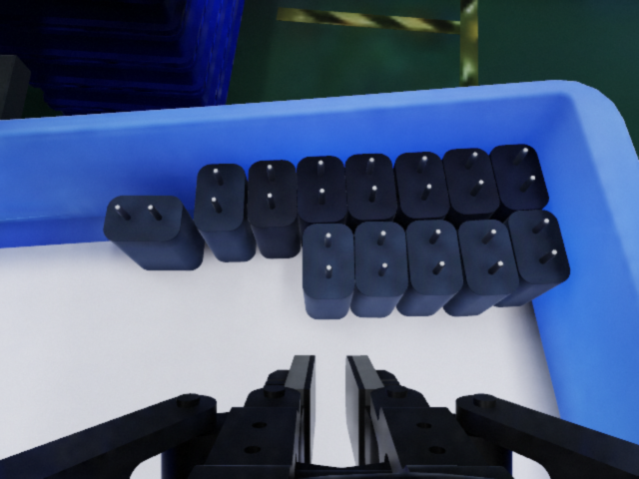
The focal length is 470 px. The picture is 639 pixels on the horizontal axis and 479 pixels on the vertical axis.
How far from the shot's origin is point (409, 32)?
132.1cm

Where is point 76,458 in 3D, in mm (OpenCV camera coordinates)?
(-40, 36, 76)

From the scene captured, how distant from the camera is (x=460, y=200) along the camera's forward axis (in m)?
0.227

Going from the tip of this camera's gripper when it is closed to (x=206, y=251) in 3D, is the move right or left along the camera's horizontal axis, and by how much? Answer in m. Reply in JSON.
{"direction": "left", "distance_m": 0.069}

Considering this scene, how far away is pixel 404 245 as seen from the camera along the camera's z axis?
0.715 ft

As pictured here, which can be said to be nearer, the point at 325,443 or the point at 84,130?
the point at 84,130

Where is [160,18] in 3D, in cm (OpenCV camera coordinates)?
(-29.2, -40.5, 85.5)

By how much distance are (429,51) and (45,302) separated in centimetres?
126.8

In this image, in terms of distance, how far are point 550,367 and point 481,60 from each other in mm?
1231

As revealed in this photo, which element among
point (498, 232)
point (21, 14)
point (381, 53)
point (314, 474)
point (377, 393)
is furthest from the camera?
point (381, 53)

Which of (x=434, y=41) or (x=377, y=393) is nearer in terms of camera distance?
(x=377, y=393)

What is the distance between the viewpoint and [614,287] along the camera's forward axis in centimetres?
18.6

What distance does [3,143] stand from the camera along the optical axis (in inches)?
8.07

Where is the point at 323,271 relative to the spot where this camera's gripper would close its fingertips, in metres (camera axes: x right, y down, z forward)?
(-0.002, -0.033, 0.069)

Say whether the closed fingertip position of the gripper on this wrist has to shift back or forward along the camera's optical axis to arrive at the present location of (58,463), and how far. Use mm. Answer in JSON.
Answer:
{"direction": "back", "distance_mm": 70}

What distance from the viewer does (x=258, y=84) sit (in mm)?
1270

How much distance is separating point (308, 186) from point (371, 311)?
0.235 ft

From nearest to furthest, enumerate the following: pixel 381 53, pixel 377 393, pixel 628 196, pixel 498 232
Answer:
pixel 377 393 → pixel 628 196 → pixel 498 232 → pixel 381 53

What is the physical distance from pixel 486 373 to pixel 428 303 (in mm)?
54

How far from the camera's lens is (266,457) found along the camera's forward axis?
66 mm

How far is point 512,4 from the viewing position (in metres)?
1.350

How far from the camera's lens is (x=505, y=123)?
0.736ft

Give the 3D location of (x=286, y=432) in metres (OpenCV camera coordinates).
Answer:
(-0.005, 0.031, 0.074)

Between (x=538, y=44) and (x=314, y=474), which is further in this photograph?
(x=538, y=44)

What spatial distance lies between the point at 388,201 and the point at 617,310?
0.105 m

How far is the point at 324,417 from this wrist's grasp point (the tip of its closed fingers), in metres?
0.100

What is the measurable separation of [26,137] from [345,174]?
14.4 cm
